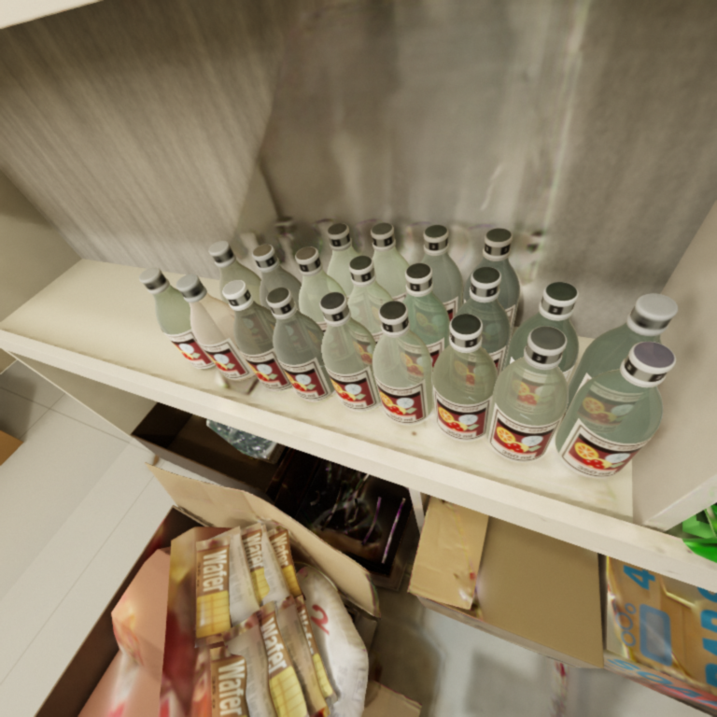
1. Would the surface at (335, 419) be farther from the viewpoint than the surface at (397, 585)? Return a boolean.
False
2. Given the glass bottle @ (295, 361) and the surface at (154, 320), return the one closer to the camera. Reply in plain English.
I'd say the glass bottle @ (295, 361).
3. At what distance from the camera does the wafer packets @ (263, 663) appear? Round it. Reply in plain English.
That's 17 in.
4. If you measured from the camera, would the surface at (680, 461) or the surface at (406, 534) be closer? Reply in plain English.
The surface at (680, 461), by the look of it.
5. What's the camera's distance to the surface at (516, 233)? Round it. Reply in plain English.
Looks like 17 in.
